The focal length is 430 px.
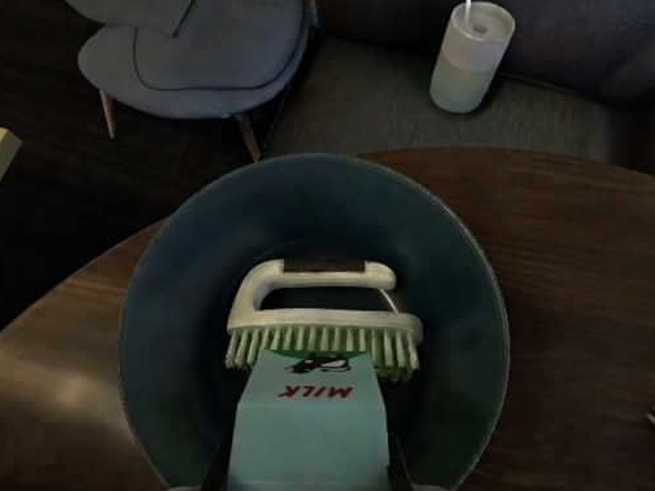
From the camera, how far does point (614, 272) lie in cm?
27.3

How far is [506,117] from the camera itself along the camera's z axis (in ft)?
3.519

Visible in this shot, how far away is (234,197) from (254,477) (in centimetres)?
13.8

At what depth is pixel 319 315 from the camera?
0.224 meters

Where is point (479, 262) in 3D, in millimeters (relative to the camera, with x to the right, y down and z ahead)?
(72, 8, 208)

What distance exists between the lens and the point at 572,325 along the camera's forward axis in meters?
0.262

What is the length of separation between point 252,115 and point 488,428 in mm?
1530

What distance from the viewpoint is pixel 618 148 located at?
894 millimetres

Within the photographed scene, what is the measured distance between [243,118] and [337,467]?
4.118ft

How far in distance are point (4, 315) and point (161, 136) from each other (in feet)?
2.492

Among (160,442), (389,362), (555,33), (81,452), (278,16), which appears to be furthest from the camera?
(278,16)

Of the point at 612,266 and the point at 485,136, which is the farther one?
the point at 485,136

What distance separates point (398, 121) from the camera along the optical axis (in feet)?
3.516

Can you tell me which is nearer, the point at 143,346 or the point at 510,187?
the point at 143,346

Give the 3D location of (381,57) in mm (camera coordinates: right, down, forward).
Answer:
(142, -490, 1134)

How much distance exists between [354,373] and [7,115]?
1908mm

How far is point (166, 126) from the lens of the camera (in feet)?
5.116

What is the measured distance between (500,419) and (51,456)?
9.90 inches

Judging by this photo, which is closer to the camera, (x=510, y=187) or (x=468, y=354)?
(x=468, y=354)

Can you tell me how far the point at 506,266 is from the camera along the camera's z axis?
0.274m

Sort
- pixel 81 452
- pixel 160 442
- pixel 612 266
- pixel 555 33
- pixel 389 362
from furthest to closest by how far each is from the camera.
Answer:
pixel 555 33 > pixel 612 266 > pixel 81 452 > pixel 389 362 > pixel 160 442

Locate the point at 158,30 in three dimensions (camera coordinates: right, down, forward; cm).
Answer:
(-43.8, -55.9, 112.8)

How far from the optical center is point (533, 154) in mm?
299
